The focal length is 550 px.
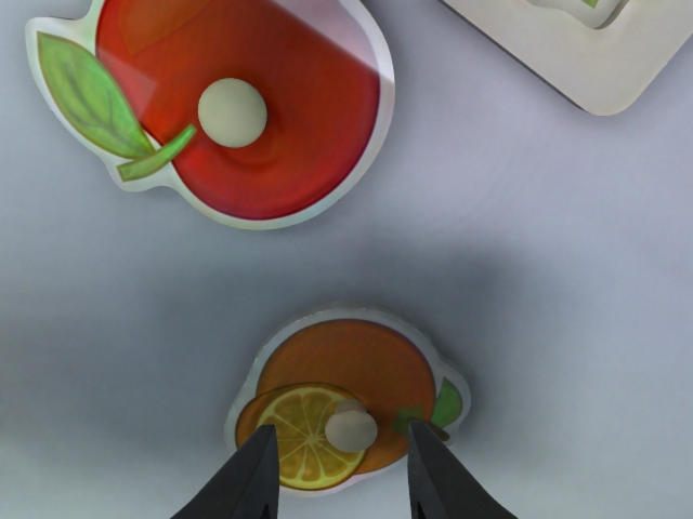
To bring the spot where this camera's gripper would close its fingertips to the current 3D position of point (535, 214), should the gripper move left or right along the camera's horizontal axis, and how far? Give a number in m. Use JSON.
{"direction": "right", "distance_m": 0.044}

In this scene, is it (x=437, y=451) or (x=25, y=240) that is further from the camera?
(x=25, y=240)

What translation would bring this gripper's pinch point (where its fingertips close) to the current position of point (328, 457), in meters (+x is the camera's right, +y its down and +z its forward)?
(-0.004, 0.017, 0.040)

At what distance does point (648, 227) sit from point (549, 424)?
60mm

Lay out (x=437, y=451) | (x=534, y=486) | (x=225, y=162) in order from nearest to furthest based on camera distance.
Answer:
(x=437, y=451), (x=225, y=162), (x=534, y=486)

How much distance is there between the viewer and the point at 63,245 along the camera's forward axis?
5.08 inches

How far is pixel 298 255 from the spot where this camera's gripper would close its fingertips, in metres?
0.045

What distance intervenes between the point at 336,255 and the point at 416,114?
0.037 metres

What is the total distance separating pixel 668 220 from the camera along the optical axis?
0.419 ft

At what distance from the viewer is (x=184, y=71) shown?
10.9 cm

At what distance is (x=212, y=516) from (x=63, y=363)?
0.294 feet

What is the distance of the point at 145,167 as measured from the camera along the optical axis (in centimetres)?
11.7

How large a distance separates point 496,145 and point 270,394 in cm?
8.3

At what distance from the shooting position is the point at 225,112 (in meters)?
0.103

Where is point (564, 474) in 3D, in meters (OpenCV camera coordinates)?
(0.064, 0.063, 0.160)

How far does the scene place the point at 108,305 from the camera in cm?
13.6

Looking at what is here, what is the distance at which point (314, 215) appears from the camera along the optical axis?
122mm

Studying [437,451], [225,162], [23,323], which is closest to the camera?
[437,451]

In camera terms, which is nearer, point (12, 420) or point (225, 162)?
point (225, 162)

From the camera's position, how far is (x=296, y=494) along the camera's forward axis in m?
0.157

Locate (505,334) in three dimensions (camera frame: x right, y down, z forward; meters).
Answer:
(0.041, 0.019, 0.140)

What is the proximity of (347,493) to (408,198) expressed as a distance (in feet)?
0.304

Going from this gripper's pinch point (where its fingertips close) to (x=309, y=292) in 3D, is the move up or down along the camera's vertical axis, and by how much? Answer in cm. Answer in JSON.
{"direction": "up", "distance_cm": 3.0}

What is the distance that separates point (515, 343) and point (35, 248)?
0.120 m

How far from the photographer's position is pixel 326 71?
0.110 metres

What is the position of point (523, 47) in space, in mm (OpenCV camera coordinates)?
(34, -41, 105)

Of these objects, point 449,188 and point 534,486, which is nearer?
point 449,188
